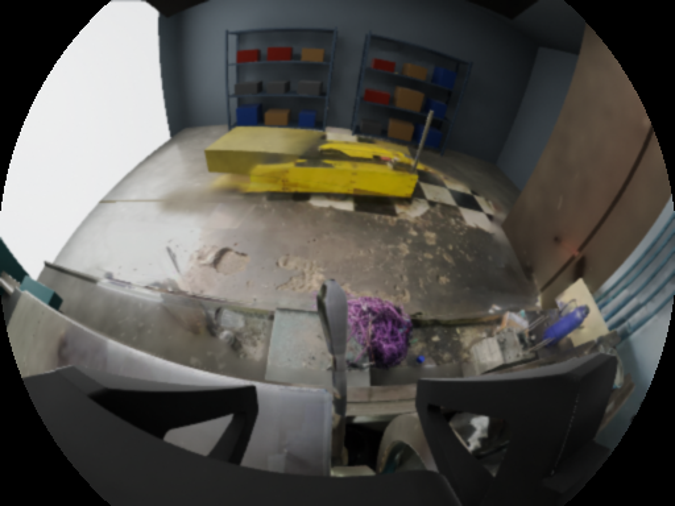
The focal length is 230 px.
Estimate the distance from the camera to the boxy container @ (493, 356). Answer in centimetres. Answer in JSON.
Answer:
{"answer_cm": 69.8}
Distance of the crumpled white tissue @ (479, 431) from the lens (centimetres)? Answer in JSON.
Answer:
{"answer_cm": 61.8}
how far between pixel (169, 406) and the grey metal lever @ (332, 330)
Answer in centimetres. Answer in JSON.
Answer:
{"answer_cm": 12.2}
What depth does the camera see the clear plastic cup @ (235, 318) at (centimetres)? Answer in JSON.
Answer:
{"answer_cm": 84.6}
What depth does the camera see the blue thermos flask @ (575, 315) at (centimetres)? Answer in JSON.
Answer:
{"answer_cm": 65.5}
